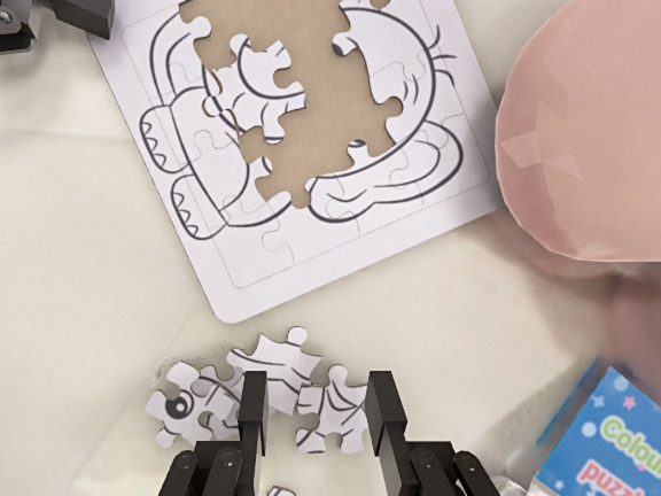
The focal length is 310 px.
I'm checking: the white jigsaw tile located at 327,404 further than 5.3 cm from the camera? (yes/no)
Yes

So how far away from us is the surface at 585,464 in this picture?
13.5 cm

Depth to the surface at 289,223, please.
12.4 cm

